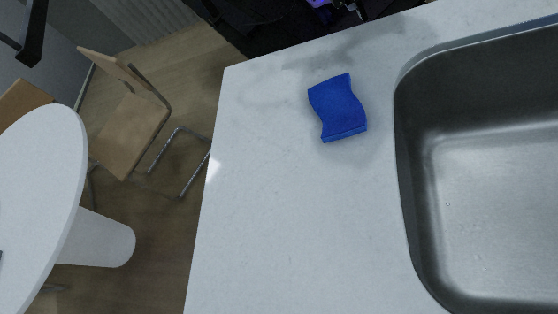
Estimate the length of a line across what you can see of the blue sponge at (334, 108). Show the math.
True span: about 7.0 cm
Endpoints: (316, 114), (359, 101)
Span in pixels = sqrt((359 - 316)^2 + (114 - 101)^2) = 45 px
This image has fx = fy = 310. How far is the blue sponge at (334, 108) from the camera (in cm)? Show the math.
Depth = focal length * true span / span in pixels = 310 * 7.0 / 45 = 48.2 cm
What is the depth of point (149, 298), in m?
1.726
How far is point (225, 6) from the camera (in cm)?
113.9
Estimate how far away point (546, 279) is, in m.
0.491
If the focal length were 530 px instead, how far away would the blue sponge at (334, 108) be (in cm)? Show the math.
Depth = focal length * true span / span in pixels = 530 * 7.0 / 45 = 82.4 cm
